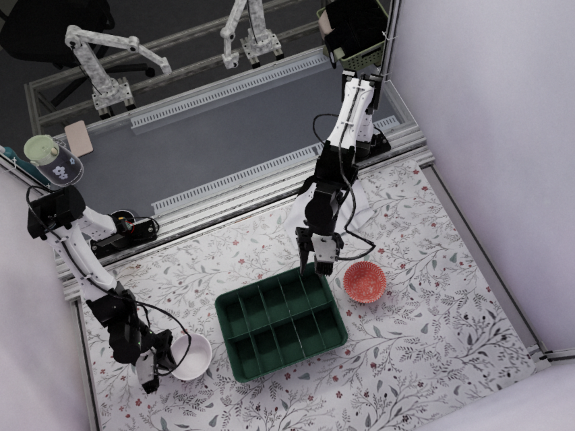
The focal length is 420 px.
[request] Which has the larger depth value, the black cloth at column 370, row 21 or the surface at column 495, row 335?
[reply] The black cloth at column 370, row 21.
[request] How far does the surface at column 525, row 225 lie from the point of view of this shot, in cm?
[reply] Approximately 102.9 cm.
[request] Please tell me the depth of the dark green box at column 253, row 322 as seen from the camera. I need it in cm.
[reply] Approximately 119.7 cm.
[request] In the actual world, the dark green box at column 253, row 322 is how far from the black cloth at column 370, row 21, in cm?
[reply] Approximately 103.5 cm.
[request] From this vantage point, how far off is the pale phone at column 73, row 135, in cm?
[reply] Approximately 150.3 cm.
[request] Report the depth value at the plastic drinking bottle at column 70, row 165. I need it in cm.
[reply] Approximately 137.3 cm.
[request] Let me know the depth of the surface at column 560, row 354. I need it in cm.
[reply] Approximately 103.2 cm.
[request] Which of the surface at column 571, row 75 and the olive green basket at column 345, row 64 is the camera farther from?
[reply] The olive green basket at column 345, row 64.
